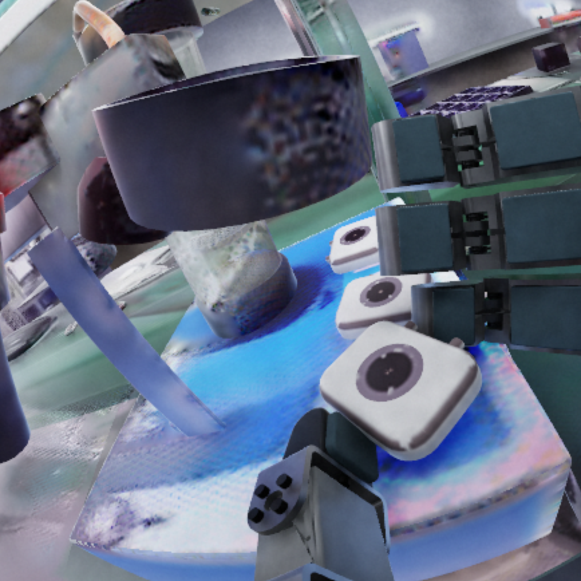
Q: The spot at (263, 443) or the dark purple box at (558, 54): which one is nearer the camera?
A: the spot at (263, 443)
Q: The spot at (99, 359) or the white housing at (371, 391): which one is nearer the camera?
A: the white housing at (371, 391)
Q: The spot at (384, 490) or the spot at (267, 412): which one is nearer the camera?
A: the spot at (384, 490)
